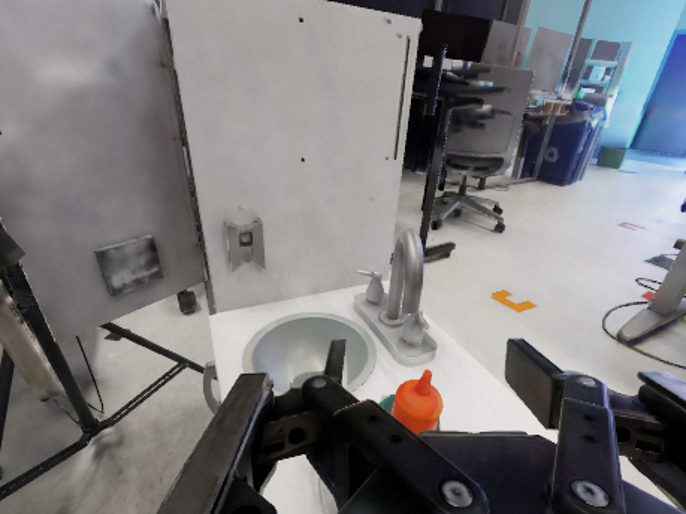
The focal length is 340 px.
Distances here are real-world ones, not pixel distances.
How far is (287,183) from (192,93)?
0.463ft

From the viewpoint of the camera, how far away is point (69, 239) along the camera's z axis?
1.704 feet

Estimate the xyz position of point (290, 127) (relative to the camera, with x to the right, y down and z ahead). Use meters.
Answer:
(-0.062, -0.159, 0.428)

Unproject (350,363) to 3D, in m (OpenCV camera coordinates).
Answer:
(0.013, 0.149, 0.462)

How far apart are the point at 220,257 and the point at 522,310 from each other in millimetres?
1281

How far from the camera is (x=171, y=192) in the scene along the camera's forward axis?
619 millimetres

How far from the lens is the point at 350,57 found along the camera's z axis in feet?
1.38

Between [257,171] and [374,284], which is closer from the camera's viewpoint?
[257,171]

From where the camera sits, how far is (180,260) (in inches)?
26.40

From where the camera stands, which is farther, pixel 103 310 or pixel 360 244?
pixel 103 310

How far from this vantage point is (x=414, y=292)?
34.3cm

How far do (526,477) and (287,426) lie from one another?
66 millimetres

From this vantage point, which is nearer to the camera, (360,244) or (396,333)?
(396,333)

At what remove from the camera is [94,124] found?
0.51 meters

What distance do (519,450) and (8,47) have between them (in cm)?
61.9

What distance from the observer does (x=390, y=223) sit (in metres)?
0.55

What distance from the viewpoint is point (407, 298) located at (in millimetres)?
349
